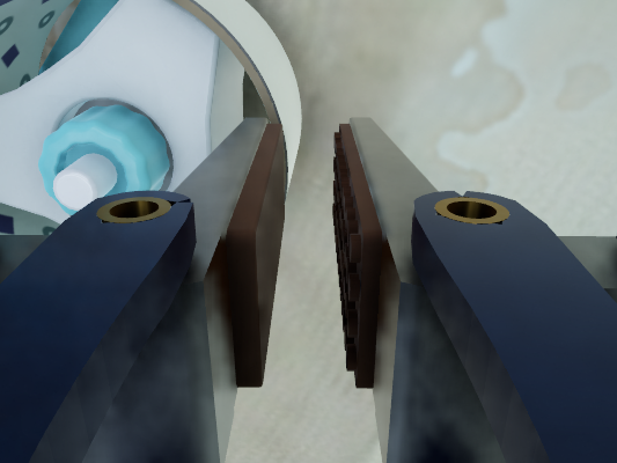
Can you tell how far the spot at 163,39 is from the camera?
The depth is 11 cm.
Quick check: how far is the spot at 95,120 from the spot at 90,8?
About 6 cm, straight-line.
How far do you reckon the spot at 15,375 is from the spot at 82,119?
They're about 9 cm apart.
